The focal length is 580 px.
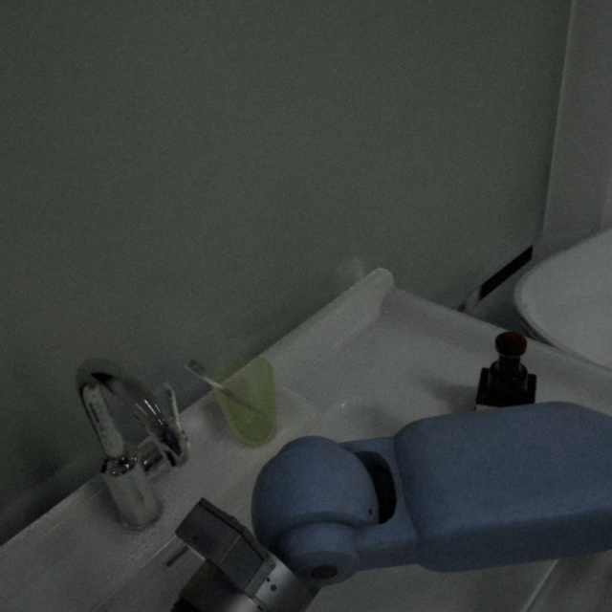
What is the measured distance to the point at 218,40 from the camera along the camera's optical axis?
75.3cm

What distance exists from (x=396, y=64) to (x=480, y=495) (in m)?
0.81

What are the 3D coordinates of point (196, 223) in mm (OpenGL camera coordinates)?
(-156, 118, -832)

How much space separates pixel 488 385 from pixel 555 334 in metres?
0.77

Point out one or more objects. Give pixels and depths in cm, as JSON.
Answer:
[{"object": "toothbrush", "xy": [193, 368], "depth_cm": 62.6}, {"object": "yellow-green cup", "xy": [252, 373], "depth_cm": 74.3}, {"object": "chrome tap", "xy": [139, 511], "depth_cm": 64.3}]

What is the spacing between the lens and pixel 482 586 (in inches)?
27.58

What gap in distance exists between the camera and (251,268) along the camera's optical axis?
36.87 inches

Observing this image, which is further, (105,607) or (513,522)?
(105,607)

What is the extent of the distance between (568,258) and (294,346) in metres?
0.84

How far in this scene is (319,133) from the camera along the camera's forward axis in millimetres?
932

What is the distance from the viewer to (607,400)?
0.73 m

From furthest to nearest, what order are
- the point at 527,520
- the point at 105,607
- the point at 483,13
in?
the point at 483,13 → the point at 105,607 → the point at 527,520

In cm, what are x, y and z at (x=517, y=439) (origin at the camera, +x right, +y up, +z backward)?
(15.2, -9.6, -42.0)

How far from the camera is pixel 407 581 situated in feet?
2.37

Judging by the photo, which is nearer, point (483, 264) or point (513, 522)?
point (513, 522)

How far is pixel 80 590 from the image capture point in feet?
2.00

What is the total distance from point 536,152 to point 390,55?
2.119 feet

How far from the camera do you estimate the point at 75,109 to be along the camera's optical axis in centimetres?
66.2
